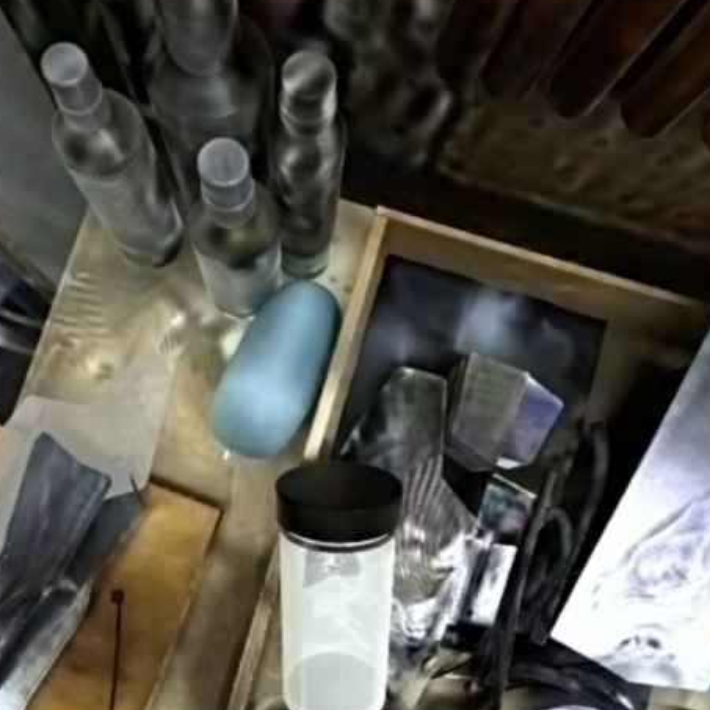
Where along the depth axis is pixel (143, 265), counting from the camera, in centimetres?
29 centimetres
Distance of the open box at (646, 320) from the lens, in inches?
12 inches
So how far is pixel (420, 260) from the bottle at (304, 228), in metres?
0.07 metres
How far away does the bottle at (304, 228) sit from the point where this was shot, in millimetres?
256 millimetres
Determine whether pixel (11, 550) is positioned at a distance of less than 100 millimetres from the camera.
Nope
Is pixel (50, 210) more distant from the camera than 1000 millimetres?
Nope
